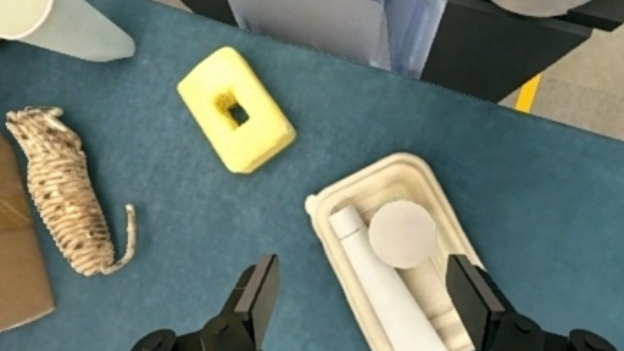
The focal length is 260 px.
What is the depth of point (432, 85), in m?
0.269
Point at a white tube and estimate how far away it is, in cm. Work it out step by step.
Pixel: (383, 288)
Opposite edges: (379, 319), (412, 297)
Span in the image = sqrt((412 - 379)^2 + (319 - 297)^2) = 40 px
Physical span ≈ 3.4 cm
Depth = focal length * physical span / span in the image = 260 * 3.4 / 40 = 22.1 cm
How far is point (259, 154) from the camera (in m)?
0.255
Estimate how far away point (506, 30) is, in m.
0.286
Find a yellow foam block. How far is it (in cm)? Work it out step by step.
Pixel: (222, 127)
Opposite edges: (201, 62), (268, 159)
Span in the image = sqrt((268 - 201)^2 + (159 - 62)^2) = 118 px
Physical span ≈ 11.5 cm
Depth = focal length * physical span / span in the image = 260 * 11.5 / 118 = 25.3 cm
